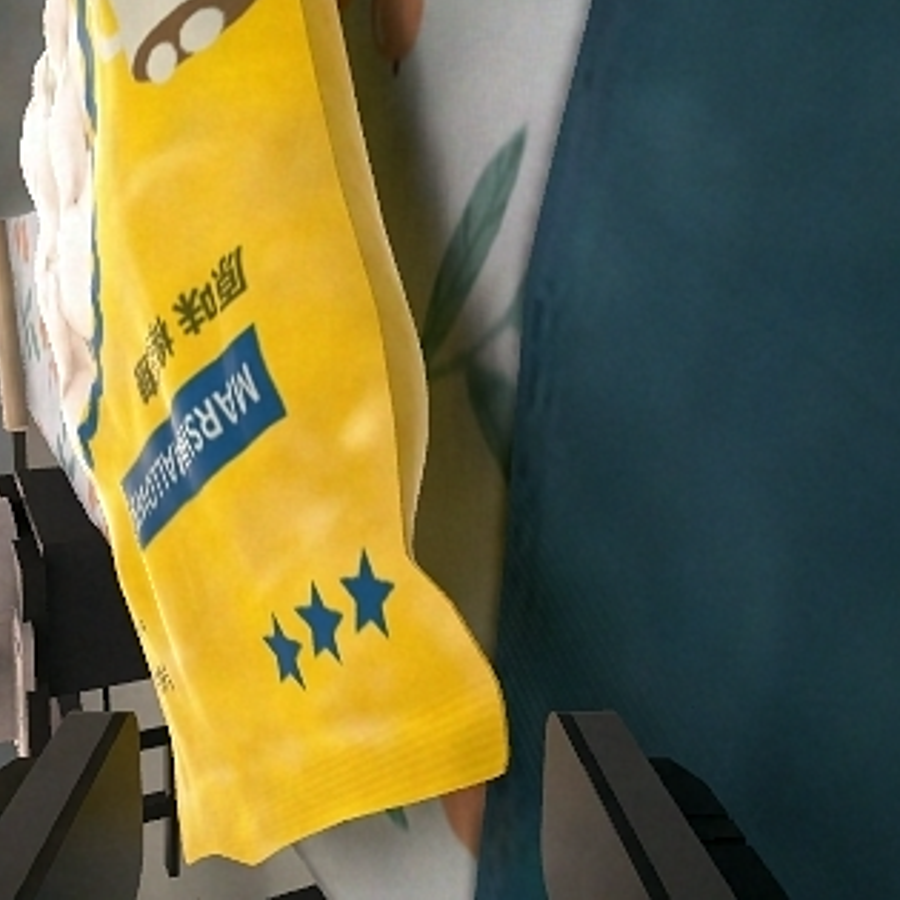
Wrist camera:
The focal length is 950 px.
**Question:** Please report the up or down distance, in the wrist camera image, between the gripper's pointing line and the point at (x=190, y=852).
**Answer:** A correction of 98 mm down.

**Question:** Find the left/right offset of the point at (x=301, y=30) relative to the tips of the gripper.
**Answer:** 7 mm left, approximately.

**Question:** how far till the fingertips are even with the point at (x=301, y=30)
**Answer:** Estimated 79 mm.

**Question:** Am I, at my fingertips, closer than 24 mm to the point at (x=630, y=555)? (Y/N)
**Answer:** N.

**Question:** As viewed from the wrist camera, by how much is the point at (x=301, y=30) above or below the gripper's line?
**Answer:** Target offset 98 mm up.

